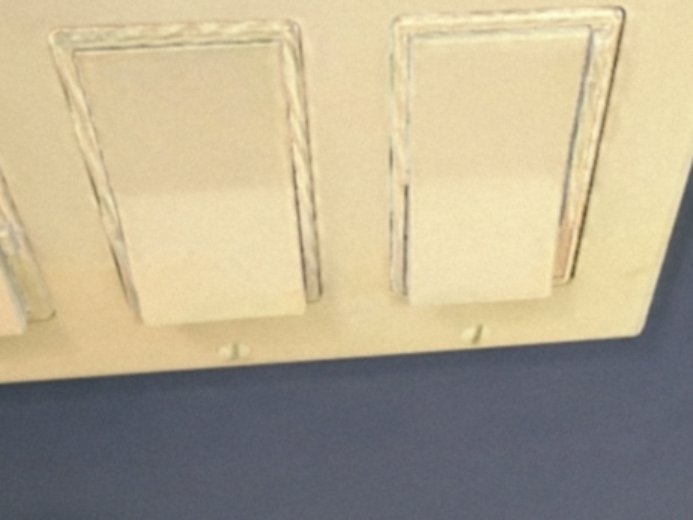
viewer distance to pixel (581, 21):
0.17 m.
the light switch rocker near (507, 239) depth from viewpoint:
0.21 m.
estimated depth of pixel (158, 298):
0.21 m.
